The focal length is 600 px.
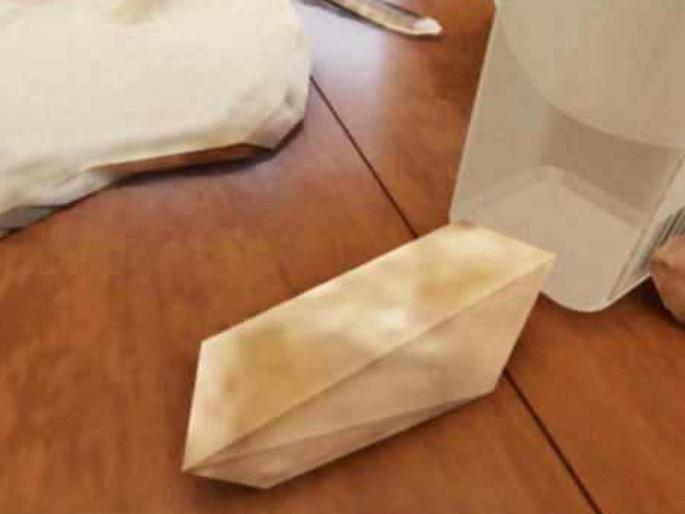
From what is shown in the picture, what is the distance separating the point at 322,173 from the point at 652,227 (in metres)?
0.084

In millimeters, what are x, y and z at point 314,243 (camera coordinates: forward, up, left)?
(144, 3, 7)

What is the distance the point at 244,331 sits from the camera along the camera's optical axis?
0.095 meters

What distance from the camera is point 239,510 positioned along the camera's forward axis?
0.094 meters

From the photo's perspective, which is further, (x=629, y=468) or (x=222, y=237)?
(x=222, y=237)

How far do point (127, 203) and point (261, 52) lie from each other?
66 millimetres

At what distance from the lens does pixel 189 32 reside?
18.5 cm

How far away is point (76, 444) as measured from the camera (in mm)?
101

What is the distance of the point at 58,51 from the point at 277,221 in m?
0.086

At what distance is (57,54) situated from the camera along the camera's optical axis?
171 millimetres

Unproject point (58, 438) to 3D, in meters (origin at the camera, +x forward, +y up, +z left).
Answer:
(0.102, -0.032, 0.049)

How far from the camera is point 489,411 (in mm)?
110

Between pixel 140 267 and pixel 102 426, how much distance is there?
41 millimetres

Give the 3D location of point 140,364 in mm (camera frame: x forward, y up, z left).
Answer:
(114, -21, 39)

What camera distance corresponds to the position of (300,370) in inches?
3.55

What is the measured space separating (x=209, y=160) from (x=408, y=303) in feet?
0.282

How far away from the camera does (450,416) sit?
0.358 feet

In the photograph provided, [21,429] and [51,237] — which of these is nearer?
[21,429]

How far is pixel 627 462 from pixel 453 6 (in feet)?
0.717

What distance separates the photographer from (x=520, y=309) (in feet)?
0.359
